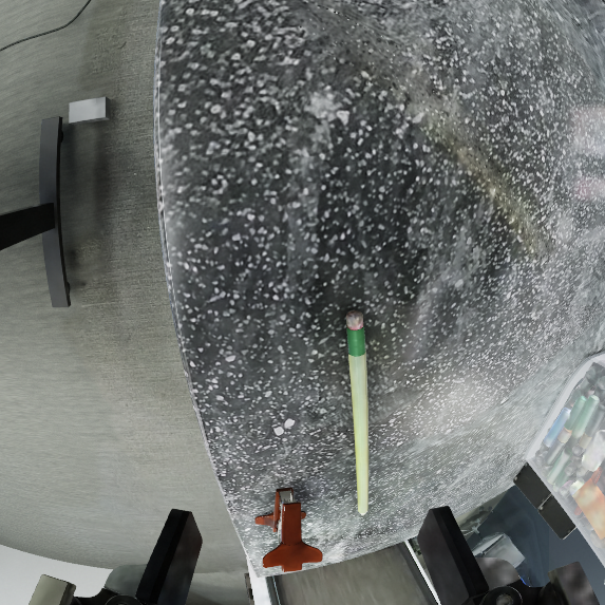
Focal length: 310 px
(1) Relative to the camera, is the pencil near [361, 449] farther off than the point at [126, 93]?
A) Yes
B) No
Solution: B
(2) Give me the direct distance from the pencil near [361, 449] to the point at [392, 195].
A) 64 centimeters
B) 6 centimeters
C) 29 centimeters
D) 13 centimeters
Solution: D
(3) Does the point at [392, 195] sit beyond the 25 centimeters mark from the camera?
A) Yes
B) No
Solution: B
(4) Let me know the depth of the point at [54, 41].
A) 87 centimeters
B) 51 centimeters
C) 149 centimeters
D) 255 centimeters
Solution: B
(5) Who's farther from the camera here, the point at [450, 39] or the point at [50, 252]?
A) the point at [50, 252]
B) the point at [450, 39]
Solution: A
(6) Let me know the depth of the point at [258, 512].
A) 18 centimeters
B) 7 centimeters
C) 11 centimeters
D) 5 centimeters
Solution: A
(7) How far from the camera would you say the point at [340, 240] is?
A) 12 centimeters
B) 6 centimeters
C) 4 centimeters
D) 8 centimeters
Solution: A
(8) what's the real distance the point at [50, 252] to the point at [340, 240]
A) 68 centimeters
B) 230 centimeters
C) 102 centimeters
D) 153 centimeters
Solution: C
